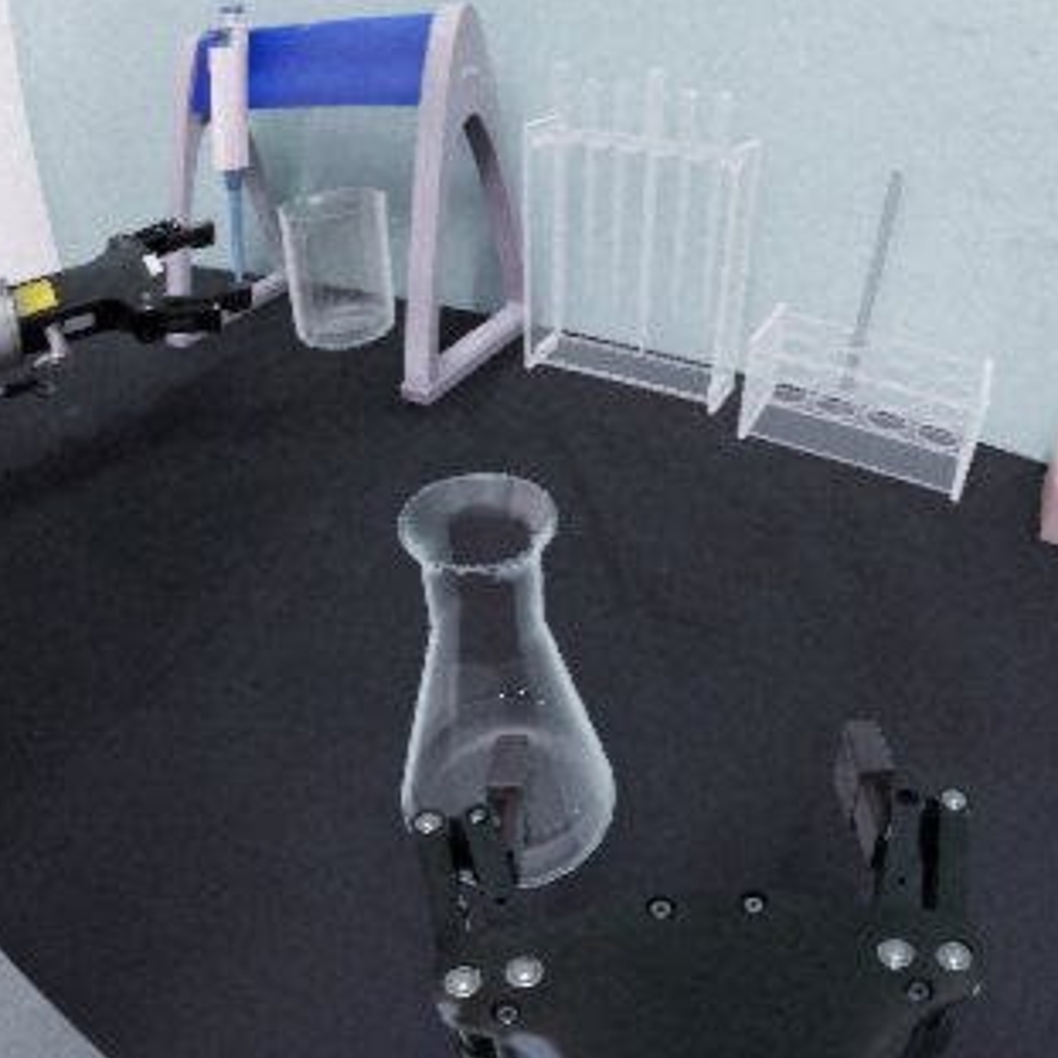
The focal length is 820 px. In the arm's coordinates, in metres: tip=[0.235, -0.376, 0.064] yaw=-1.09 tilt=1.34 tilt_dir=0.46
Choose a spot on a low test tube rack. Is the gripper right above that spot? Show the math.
Low test tube rack: pixel (872, 443)
Where the gripper would land: (649, 977)
Error right in the picture ≈ 0.165 m
Error up in the picture ≈ 0.356 m
Picture right, in the arm's axes = (cos(yaw), sin(yaw)) = (cos(-1.09), sin(-1.09)) = (0.462, -0.887)
Picture up, in the arm's axes = (-sin(yaw), cos(yaw)) = (0.887, 0.462)
Move = error right × picture right + error up × picture up = 0.165 × (0.462, -0.887) + 0.356 × (0.887, 0.462) = (0.392, 0.018) m
New position = tip + move = (0.235, -0.376) + (0.392, 0.018) = (0.627, -0.358) m
Distance to move = √(0.392² + 0.018²) = 0.392 m
Lined up (within 0.02 m)? 0.392 ≥ 0.02, so no
